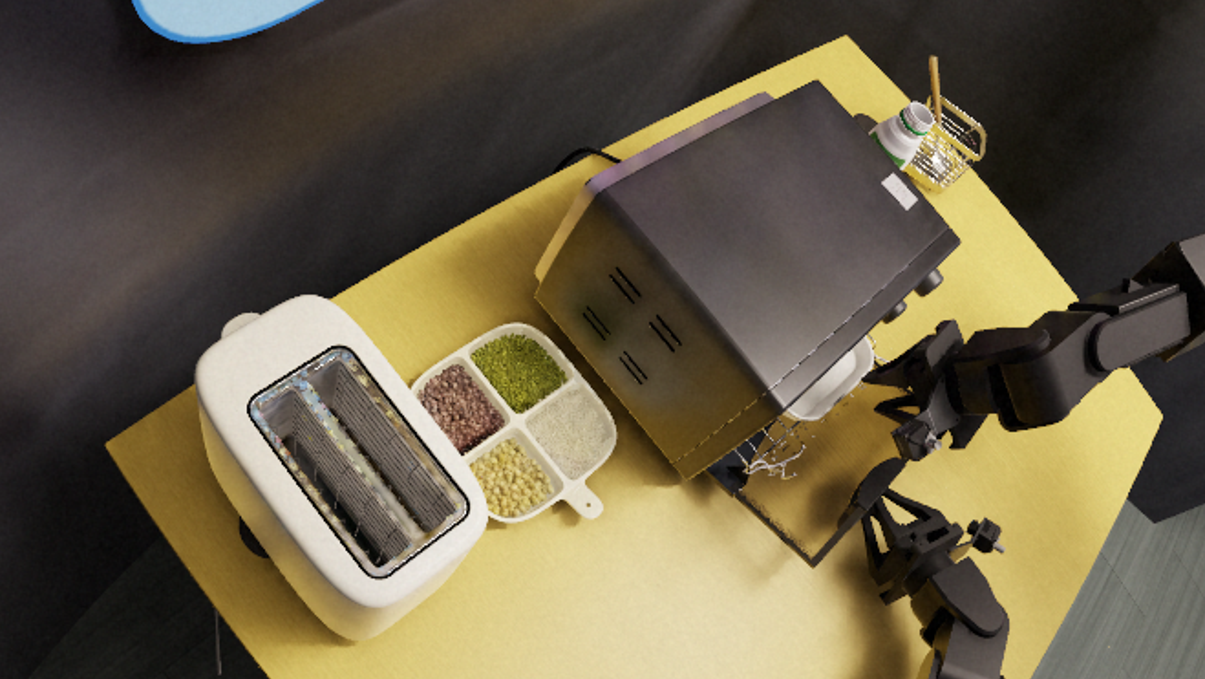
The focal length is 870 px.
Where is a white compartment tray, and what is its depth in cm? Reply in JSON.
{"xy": [518, 427], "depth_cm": 77.5}
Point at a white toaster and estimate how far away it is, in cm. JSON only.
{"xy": [275, 420], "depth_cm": 60.8}
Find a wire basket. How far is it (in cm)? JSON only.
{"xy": [917, 167], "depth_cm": 112.6}
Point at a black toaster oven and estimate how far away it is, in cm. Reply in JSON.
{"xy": [763, 216], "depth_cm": 73.0}
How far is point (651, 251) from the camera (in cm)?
67.2
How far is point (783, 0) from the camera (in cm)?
163.9
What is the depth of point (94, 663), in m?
1.207
